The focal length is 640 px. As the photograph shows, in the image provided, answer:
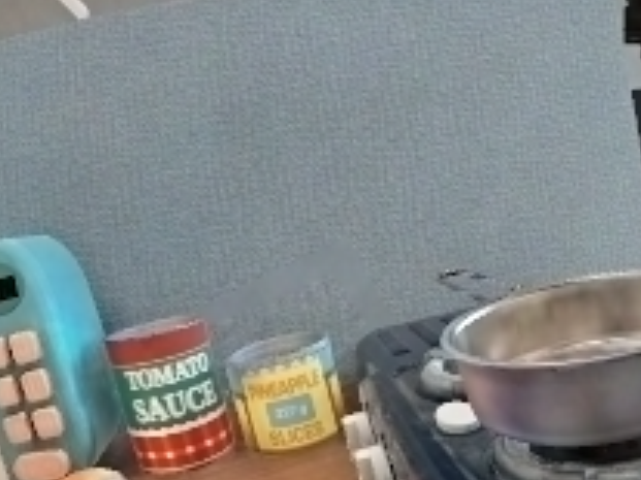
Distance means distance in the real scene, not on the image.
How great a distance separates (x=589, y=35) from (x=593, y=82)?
4.2cm

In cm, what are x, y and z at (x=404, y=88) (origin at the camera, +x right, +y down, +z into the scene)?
(6.2, -11.7, 48.2)

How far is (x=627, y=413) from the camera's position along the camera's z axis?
14.5 centimetres

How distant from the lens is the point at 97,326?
425mm

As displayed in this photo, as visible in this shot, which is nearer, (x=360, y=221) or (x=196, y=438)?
(x=196, y=438)

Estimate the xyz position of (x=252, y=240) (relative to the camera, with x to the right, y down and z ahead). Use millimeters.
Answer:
(-51, 0, 479)

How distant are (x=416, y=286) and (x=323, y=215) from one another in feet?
0.296

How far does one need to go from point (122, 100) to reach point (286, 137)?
131mm

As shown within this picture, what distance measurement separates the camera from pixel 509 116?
0.489 m

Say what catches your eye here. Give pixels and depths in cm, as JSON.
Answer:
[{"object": "tomato sauce can", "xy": [168, 385], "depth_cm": 36.0}, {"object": "silver metal pot", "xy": [565, 379], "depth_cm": 14.9}]

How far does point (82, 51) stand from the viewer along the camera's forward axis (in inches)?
18.29

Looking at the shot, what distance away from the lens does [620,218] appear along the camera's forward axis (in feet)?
1.635

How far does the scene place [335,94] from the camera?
47.9cm

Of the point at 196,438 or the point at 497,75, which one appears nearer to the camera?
the point at 196,438

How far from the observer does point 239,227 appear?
1.569 feet

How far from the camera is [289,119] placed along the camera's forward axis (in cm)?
47.7

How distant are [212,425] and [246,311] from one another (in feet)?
0.400
